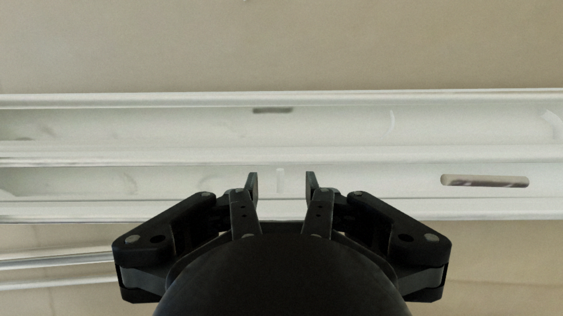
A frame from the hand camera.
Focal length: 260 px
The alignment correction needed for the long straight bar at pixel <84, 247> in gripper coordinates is 192 mm to the left and 81 mm down.
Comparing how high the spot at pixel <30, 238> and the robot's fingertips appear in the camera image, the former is lower.
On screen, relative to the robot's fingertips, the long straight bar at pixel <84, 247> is lower.
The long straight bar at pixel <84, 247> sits 211 mm from the gripper's fingertips.
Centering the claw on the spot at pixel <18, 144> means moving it 204 mm to the left and 29 mm up.
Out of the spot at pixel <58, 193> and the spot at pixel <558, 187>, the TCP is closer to the spot at pixel <58, 193>.
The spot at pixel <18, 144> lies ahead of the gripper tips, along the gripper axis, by 11 mm.
